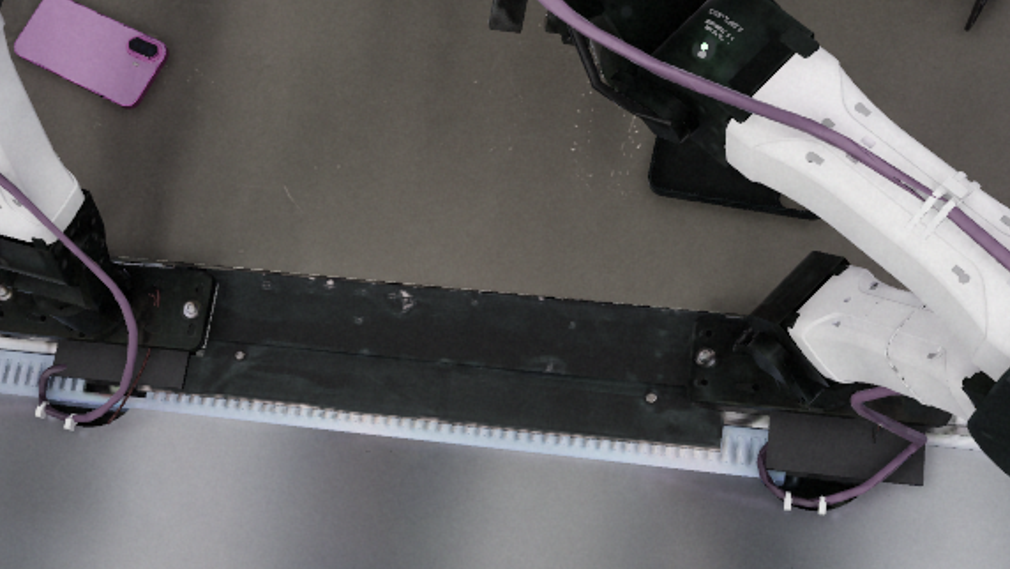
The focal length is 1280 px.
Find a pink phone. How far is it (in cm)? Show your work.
Pixel: (117, 69)
Edge pixels: (74, 84), (107, 17)
Apparent span = √((107 - 74)² + (84 - 17)²) = 75 px
Real span ≈ 7.3 cm
Depth = focal length · real span / apparent span = 1280 · 7.3 / 75 = 124.6 cm
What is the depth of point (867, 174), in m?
0.619
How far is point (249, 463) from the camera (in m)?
1.076
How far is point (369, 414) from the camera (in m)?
1.070
